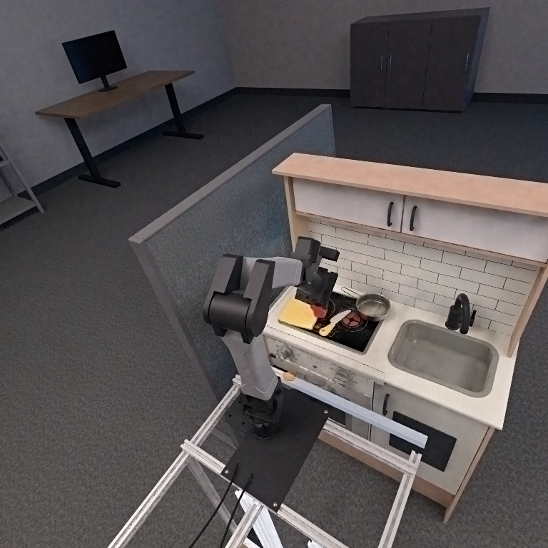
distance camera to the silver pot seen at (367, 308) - 111 centimetres
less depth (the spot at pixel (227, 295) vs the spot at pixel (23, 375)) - The spot at pixel (227, 295)
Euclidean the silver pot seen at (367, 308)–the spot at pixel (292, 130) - 69 centimetres
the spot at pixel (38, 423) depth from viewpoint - 175 centimetres
